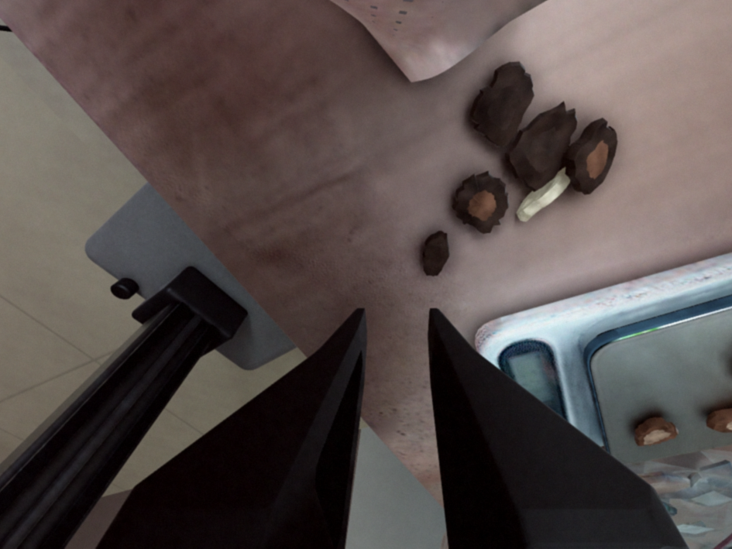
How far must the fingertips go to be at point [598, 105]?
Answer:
11.4 cm
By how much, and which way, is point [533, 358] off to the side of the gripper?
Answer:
right: 7.6 cm
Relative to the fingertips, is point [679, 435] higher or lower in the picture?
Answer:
lower
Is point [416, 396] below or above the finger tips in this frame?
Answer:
below
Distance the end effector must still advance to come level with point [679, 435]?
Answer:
2.0 cm
